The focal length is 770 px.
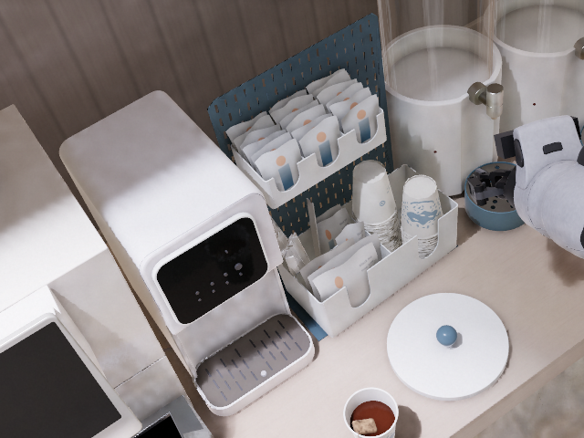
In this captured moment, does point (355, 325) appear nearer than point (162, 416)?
No

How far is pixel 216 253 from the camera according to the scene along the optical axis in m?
0.997

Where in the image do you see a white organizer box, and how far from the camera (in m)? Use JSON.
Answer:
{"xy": [328, 317], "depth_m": 1.187}

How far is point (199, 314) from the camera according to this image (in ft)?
3.441

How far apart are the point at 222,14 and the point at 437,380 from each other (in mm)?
689

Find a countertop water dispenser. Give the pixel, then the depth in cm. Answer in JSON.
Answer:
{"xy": [196, 214], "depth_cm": 97.6}

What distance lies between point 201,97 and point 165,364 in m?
0.510

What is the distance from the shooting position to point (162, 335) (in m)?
1.297

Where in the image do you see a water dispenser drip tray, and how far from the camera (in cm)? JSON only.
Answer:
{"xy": [304, 359], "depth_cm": 119.3}

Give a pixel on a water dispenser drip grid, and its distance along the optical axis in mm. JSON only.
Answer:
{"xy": [247, 348], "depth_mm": 1219}

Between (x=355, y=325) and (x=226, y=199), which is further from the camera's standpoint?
(x=355, y=325)

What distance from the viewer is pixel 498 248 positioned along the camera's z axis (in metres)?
1.292

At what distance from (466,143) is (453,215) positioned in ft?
0.440

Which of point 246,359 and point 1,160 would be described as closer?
point 1,160

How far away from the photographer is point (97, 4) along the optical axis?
1169 mm

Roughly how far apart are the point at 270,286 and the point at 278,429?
0.216m

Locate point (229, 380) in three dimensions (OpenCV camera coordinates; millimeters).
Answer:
(-96, 247, 1188)

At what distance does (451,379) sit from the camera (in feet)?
3.742

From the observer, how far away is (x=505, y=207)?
1283 millimetres

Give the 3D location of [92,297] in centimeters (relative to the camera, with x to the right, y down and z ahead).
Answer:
(-24.0, 9.5, 93.9)

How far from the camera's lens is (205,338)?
1202 millimetres
